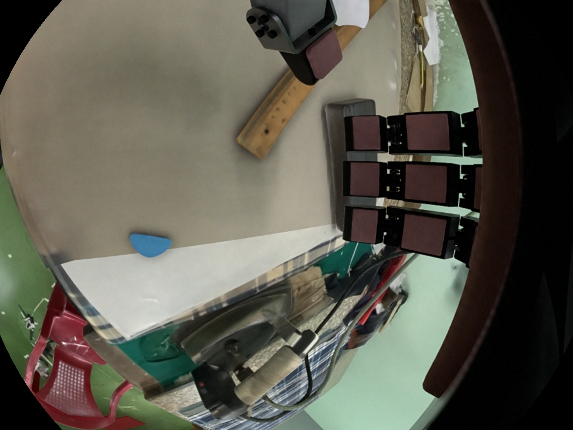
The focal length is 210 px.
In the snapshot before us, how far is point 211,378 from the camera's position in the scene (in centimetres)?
22.6

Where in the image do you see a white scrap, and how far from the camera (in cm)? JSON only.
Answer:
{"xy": [428, 22], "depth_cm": 28.6}

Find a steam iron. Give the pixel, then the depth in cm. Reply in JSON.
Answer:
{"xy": [221, 353], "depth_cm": 25.5}

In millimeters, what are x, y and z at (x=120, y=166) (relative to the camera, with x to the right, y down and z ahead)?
(-132, -39, 132)

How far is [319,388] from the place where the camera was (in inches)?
11.23

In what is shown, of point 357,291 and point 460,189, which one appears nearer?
point 460,189

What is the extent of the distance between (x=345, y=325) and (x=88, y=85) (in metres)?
0.717

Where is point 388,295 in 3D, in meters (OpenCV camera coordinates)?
(0.317, 0.253, 0.585)

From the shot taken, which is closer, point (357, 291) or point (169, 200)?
point (169, 200)

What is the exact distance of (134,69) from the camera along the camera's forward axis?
0.108 meters

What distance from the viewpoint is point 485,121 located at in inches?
0.42

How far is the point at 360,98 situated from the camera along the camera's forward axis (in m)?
0.243

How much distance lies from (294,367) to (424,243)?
23.5cm

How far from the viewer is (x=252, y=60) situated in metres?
0.161

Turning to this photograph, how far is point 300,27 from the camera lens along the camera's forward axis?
67 millimetres

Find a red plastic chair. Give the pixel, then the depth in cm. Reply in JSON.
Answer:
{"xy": [75, 324], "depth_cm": 49.4}

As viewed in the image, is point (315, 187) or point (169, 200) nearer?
point (169, 200)

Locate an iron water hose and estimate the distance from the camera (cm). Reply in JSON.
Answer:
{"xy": [374, 299], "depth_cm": 33.5}

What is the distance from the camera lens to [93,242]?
133 millimetres

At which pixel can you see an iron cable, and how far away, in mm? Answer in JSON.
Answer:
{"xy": [346, 292], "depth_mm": 393}

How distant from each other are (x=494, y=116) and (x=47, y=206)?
22.9 centimetres

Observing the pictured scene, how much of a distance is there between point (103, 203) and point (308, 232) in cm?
25.0

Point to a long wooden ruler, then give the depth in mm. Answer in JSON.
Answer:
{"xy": [257, 127], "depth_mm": 186}
